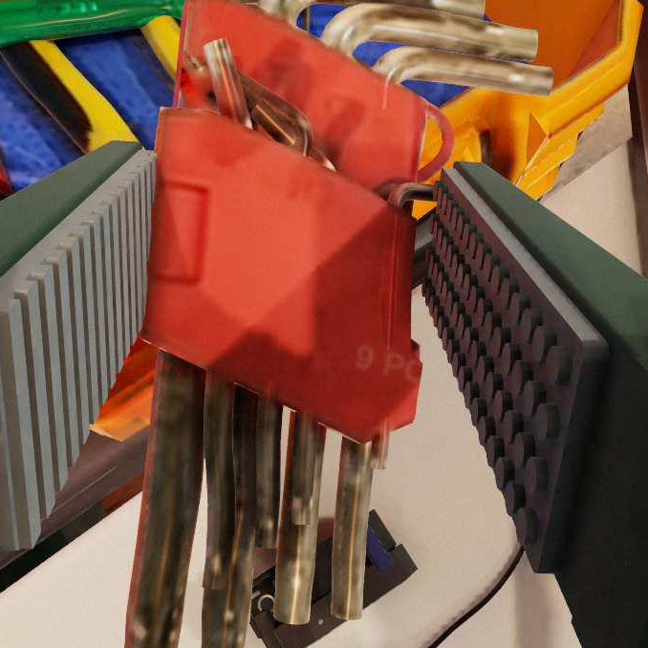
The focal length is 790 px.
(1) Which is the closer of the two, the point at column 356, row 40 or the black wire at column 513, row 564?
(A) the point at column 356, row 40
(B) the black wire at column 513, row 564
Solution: (A) the point at column 356, row 40
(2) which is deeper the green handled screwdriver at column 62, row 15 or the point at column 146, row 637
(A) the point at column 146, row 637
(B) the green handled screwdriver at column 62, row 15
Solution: (B) the green handled screwdriver at column 62, row 15
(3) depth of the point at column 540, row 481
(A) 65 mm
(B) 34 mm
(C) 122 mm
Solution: (A) 65 mm
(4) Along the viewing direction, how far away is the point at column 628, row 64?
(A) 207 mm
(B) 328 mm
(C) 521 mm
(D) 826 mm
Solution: (A) 207 mm
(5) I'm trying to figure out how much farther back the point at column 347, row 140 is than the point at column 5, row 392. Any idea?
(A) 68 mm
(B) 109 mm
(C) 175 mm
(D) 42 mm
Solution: (A) 68 mm
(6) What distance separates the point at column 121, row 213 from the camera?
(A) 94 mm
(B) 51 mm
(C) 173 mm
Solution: (A) 94 mm
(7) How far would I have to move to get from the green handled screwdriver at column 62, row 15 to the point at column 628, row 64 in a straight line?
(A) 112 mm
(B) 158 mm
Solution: (B) 158 mm
